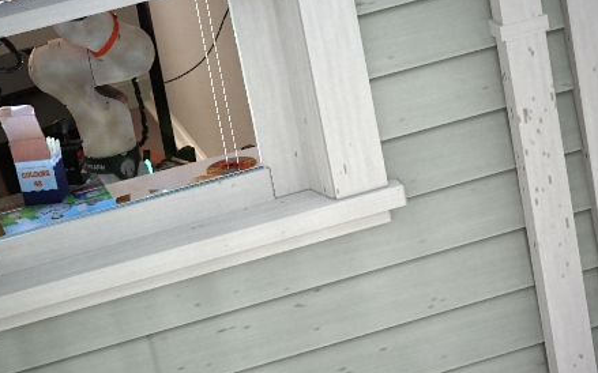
what's the gap in depth from point x=97, y=199 to point x=130, y=131
Roughly is fine. Around 2 feet deeper.
From where this photo was taken, how far away is the black clamp at x=68, y=149? Roughly is fine. Roughly 13 feet from the viewpoint.
Where along the depth axis is point x=42, y=196, counting from the camera? Roughly is fine. 13 feet or so.
depth from camera for point x=53, y=211
Roughly is fine. 13 feet from the camera.
Is point x=2, y=142 less than 6.4 feet from the camera? no
